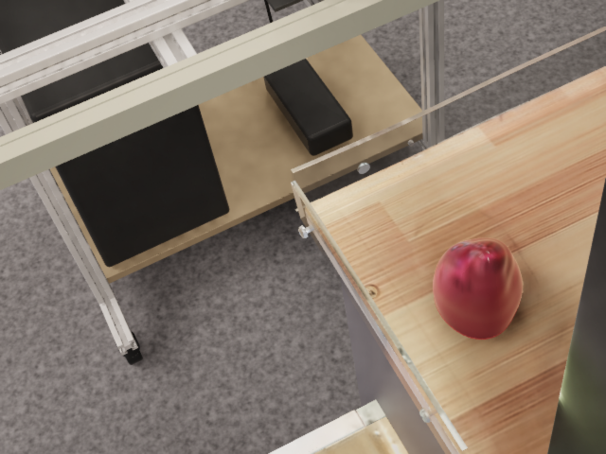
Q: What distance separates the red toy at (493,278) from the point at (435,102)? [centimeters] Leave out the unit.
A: 74.5
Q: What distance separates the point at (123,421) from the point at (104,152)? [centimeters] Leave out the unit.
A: 32.1
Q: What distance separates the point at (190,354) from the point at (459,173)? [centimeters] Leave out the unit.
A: 70.8
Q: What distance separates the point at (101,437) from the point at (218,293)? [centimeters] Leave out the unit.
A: 22.2
